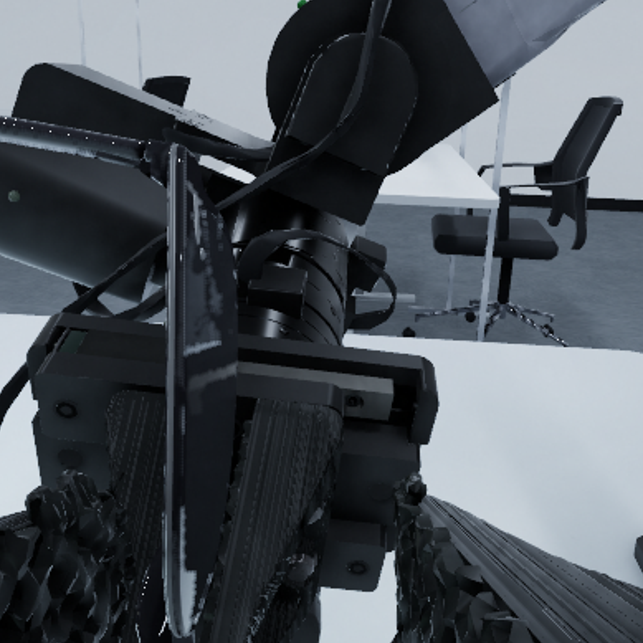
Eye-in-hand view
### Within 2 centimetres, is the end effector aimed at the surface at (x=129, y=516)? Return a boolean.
false

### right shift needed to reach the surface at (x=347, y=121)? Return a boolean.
true

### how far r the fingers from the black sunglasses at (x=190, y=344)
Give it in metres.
0.026 metres

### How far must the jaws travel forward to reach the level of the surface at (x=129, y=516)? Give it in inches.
2.0 inches

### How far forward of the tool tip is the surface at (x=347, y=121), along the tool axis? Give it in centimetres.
13.7 centimetres

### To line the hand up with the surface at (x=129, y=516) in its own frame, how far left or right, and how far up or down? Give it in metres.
left 0.032 metres, down 0.028 metres

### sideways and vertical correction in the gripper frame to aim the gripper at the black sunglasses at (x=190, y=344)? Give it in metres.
left 0.010 metres, up 0.021 metres

